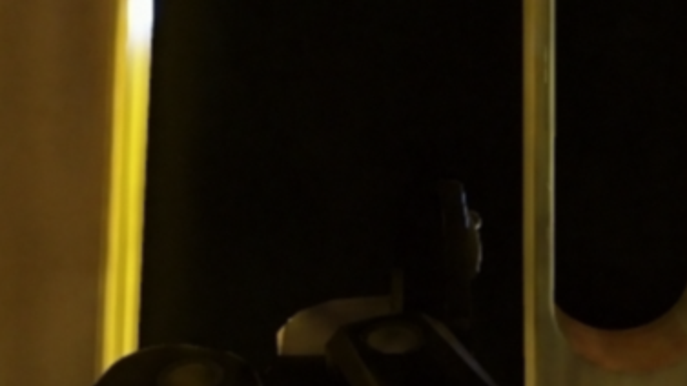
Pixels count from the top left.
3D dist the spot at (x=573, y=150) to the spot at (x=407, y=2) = 0.029 m.
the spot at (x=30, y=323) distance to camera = 0.168 m.
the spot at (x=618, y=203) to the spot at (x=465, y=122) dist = 0.023 m.
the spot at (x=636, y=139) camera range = 0.178 m.
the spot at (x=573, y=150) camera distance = 0.178 m.
